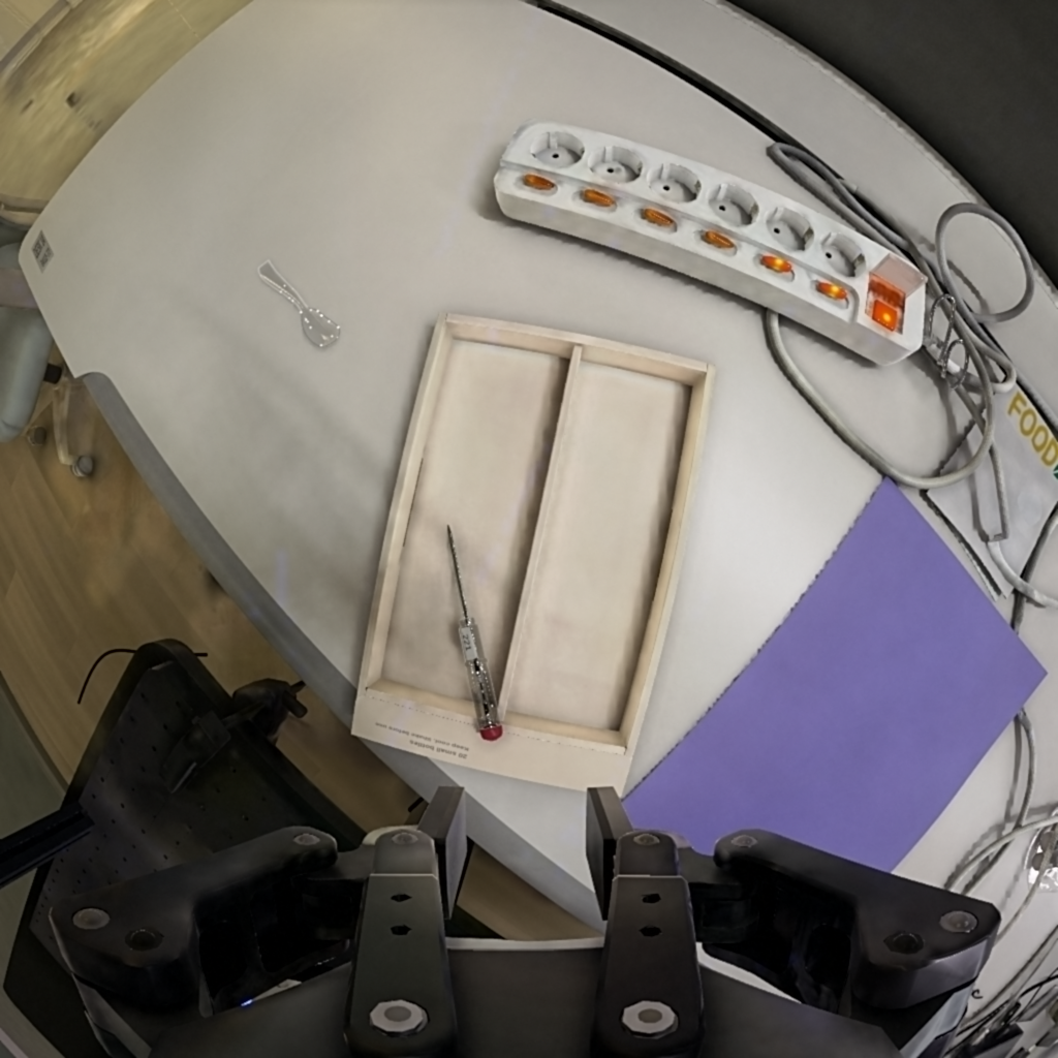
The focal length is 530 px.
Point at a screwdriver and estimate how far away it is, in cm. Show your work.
Location: (476, 666)
Edge pixels: (448, 544), (494, 740)
Apparent size = √((494 - 448)² + (740 - 544)²) = 201 px
True size ≈ 12.8 cm
Distance = focal length · true size / apparent size = 530 · 12.8 / 201 = 33.8 cm
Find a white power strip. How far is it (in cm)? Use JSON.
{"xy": [677, 226], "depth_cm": 30.9}
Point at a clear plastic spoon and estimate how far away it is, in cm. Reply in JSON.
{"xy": [328, 330], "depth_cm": 36.2}
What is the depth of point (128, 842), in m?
0.332
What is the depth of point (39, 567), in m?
1.166
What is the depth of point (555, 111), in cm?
35.7
